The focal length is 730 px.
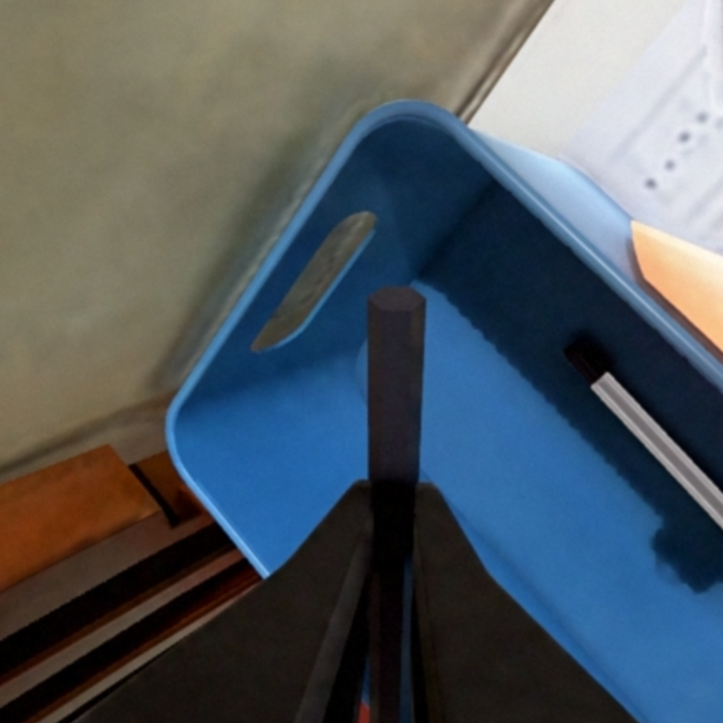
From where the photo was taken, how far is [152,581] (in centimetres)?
32.4

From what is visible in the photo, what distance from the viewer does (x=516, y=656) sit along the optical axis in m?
0.065

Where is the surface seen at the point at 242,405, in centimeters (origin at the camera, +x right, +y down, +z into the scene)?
(-4.6, 1.7, 28.7)

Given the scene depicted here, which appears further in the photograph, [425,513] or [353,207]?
[353,207]

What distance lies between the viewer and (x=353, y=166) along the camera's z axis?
0.657ft

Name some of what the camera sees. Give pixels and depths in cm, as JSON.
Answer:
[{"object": "pen", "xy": [618, 405], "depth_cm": 25.6}]

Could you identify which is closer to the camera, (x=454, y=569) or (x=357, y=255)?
(x=454, y=569)

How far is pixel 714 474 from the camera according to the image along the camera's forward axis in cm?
25.2

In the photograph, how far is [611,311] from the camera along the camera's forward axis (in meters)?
0.256

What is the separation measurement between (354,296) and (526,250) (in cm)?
6.7

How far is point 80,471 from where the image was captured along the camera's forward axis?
0.246 m

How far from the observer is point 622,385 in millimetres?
261

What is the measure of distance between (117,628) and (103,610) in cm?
1.7

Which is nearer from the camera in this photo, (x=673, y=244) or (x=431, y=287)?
(x=673, y=244)

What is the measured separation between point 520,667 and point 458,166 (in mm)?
199

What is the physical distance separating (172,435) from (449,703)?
224 mm

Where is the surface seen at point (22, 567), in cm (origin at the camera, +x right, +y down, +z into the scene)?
(-9.7, 5.9, 21.7)

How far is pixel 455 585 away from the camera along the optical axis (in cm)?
7.9
